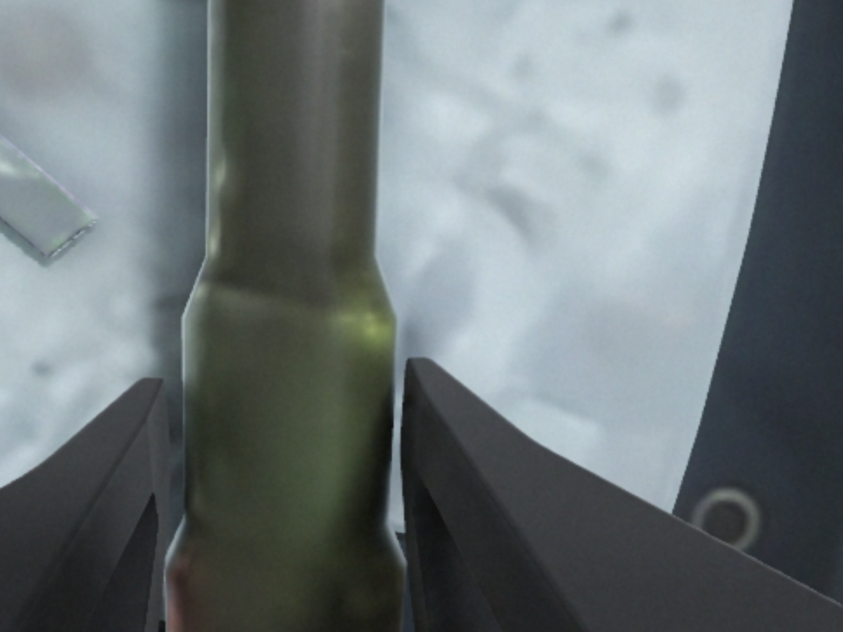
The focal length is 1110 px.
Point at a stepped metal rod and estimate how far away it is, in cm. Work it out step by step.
Position in the image: (263, 516)
Edges: (183, 336), (398, 336)
Span in pixels = 398 − 183 = 215 px
True span ≈ 2.5 cm
Distance = focal length × true span ÷ span in pixels = 1110 × 2.5 ÷ 215 = 12.9 cm
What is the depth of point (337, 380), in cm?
12.2
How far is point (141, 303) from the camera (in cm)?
16.0
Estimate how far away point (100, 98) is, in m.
0.16
